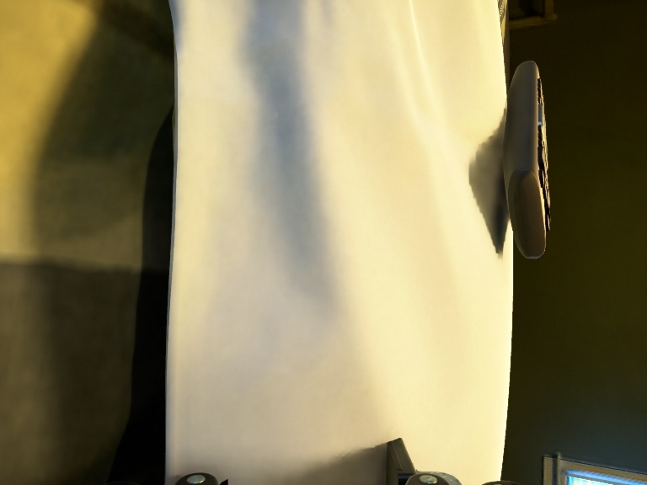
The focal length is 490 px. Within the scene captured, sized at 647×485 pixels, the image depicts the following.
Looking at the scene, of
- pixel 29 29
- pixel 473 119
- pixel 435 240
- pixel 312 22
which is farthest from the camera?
pixel 473 119

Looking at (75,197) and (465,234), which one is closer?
(75,197)

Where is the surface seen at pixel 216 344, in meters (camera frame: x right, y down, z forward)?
(-0.031, 0.029, 0.139)

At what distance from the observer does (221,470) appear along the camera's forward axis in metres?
0.141

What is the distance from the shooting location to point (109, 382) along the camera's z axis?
0.510ft

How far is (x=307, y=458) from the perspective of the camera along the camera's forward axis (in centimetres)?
15.1

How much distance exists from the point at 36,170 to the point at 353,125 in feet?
0.311

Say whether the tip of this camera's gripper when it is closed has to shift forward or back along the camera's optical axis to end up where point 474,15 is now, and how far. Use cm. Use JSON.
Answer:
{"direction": "forward", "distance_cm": 6.9}

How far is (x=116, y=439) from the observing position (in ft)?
0.517

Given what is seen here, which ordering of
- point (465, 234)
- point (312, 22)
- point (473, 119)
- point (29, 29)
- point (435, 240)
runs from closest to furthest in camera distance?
point (29, 29)
point (312, 22)
point (435, 240)
point (465, 234)
point (473, 119)

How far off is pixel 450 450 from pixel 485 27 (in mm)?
221

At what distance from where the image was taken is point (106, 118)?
154mm

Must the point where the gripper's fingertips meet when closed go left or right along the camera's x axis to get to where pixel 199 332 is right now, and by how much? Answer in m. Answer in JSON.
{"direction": "left", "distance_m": 0.032}

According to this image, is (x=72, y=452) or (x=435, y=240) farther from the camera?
(x=435, y=240)

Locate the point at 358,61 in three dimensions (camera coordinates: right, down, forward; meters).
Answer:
(0.011, -0.057, 0.154)

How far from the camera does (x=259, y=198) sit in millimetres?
144

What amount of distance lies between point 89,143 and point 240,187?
52 millimetres

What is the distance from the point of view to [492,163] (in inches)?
10.59

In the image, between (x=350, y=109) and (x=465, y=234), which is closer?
(x=350, y=109)

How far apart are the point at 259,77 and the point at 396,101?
0.049 metres

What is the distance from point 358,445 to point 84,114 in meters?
0.135

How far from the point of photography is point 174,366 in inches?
5.30

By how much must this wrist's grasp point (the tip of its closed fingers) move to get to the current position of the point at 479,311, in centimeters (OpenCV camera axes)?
(7.5, -4.9, 4.5)

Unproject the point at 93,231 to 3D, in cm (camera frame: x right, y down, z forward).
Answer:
(-7.4, -0.4, 15.8)

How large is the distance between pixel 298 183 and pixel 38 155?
2.96 inches

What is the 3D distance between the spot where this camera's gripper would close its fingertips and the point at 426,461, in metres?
0.044

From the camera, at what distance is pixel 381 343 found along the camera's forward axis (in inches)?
6.34
